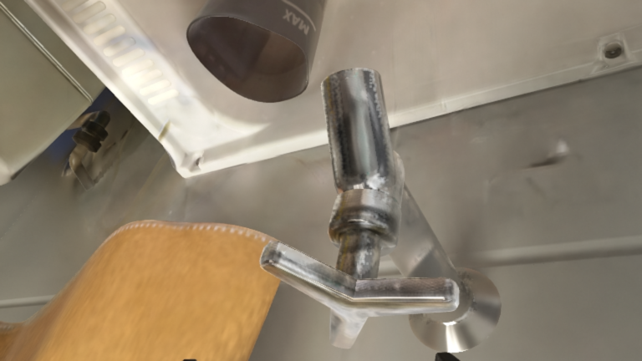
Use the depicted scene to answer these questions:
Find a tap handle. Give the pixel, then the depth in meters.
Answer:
(317,282), 0.130 meters

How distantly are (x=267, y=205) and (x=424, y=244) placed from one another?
0.19m

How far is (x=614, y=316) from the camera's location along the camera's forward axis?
18.7 centimetres

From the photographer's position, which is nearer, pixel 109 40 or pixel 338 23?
pixel 109 40

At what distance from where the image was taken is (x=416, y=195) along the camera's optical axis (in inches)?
11.26

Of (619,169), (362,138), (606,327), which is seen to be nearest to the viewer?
(362,138)

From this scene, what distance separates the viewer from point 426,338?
0.22 metres

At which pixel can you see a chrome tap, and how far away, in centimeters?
(379,224), 14.6 centimeters

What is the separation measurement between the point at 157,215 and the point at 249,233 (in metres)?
0.24

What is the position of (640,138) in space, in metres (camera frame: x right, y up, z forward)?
(0.160, 0.021, 0.236)

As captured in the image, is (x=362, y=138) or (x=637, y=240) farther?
(x=637, y=240)

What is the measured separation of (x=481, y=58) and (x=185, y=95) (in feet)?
0.78

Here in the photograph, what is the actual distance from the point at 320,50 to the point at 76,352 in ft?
1.09

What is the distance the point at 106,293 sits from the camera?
0.22 m

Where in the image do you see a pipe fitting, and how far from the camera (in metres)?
(95, 129), 0.535 metres

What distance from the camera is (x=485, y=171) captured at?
272 mm

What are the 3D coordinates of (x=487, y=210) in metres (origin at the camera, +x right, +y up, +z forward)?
(0.089, -0.016, 0.253)

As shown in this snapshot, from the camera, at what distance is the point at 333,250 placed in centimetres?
28.9

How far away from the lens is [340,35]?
1.467ft

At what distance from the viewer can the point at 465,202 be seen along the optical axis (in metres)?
0.26
